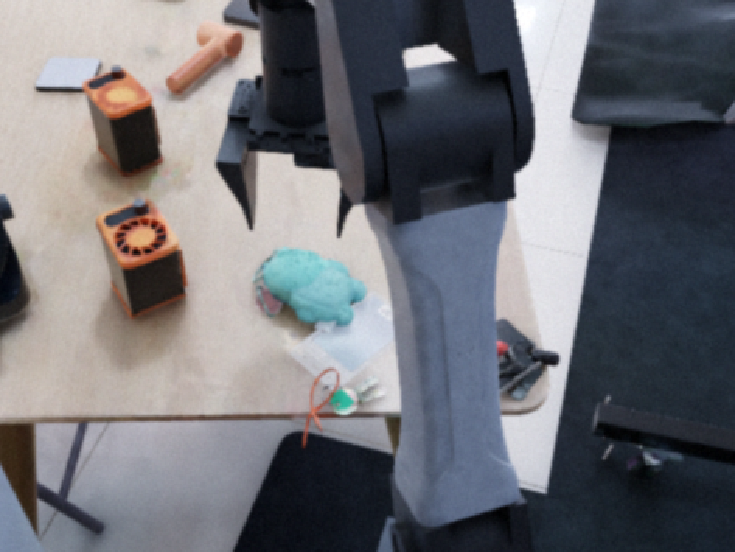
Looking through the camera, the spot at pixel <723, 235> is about 2106 mm away.
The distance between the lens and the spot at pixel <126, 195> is 1041 mm.
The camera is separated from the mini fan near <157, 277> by 883 mm.
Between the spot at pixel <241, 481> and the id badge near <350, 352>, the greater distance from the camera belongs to the spot at pixel <241, 481>.
